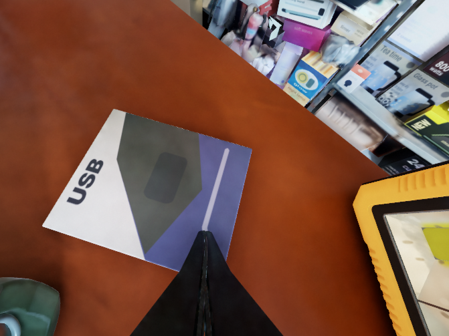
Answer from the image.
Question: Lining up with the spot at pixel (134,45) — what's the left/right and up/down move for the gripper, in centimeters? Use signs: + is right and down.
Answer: -8.2, -13.0

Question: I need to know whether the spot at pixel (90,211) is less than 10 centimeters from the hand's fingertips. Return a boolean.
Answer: True

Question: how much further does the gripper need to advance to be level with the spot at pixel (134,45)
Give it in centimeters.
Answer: 18.5

